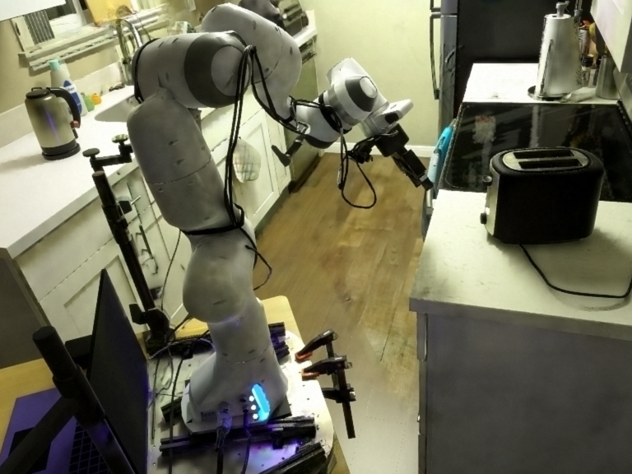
So how far away from us is the surface at (347,212) in this picture in feet? Use a full sentence. Answer: The photo places the surface at (347,212) at a depth of 10.5 ft.
Determine whether the kettle near (57,147) or the black toaster near (550,179) is closer to the camera. Use a full sentence. Answer: When the kettle near (57,147) and the black toaster near (550,179) are compared by distance to the camera, the closer is the black toaster.
Compare the depth of the surface at (36,310) and the cabinet door near (611,21); which is closer to the camera? Use a full sentence. Answer: Of the surface at (36,310) and the cabinet door near (611,21), nearest the camera position is the cabinet door near (611,21).
Depth to the surface at (561,367), please. Answer in feet. Use a full sentence. Answer: From the viewpoint of this photo, the surface at (561,367) is 3.6 ft away.
How much distance separates the camera from the paper towel roll near (567,62) in feet? Use a full sentence. Answer: From the viewpoint of this photo, the paper towel roll near (567,62) is 6.2 ft away.
If you stretched a string from the cabinet door near (611,21) straight to the black toaster near (550,179), how long would it be in feet? Use a full sentence. Answer: The cabinet door near (611,21) and the black toaster near (550,179) are 1.1 ft apart.
Report the depth value at the surface at (441,18). Answer in feet. Use a full sentence. Answer: By my estimate, the surface at (441,18) is 8.1 ft from the camera.
Estimate the camera's range to the surface at (576,192). Answer in feet. Use a full sentence. Answer: The surface at (576,192) appears at a camera distance of 3.6 ft.
